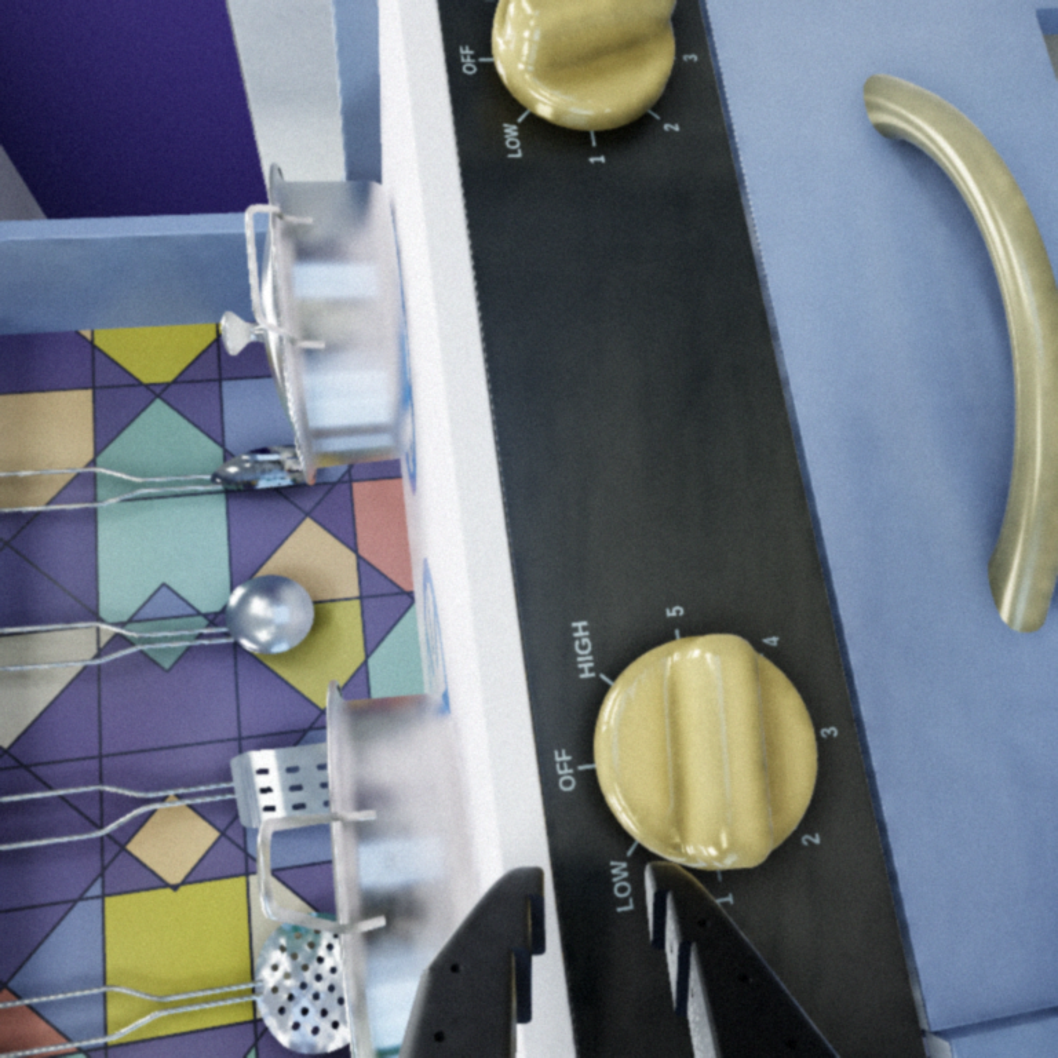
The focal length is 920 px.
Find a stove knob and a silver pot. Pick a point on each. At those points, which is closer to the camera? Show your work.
Stove knob: at (732, 796), depth ~ 14.1 cm
Silver pot: at (364, 411), depth ~ 26.9 cm
Depths: 14.1 < 26.9
Closer: stove knob
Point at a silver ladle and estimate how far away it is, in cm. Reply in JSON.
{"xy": [273, 598], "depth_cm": 36.3}
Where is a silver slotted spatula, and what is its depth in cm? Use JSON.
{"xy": [243, 780], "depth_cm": 34.9}
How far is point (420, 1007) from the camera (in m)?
0.111
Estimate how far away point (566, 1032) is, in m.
0.147
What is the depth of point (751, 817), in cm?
14.1
